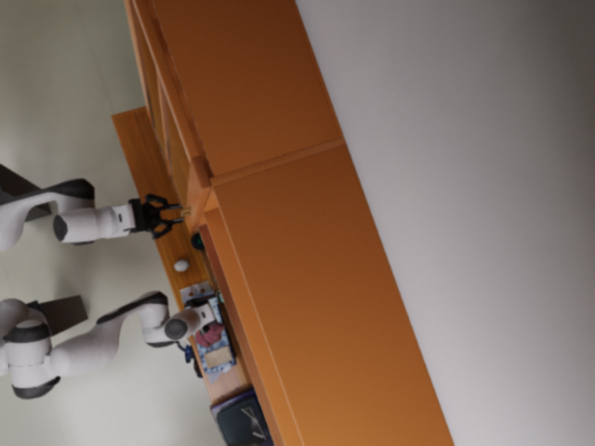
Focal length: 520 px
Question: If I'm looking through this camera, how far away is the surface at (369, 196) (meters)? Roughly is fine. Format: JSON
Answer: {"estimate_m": 1.05}

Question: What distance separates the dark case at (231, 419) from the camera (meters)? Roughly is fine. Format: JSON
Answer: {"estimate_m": 2.07}

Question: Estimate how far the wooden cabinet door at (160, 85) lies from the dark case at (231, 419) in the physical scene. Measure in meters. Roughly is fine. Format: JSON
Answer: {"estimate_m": 1.43}

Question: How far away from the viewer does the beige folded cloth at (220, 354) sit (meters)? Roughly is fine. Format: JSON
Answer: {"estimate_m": 2.10}

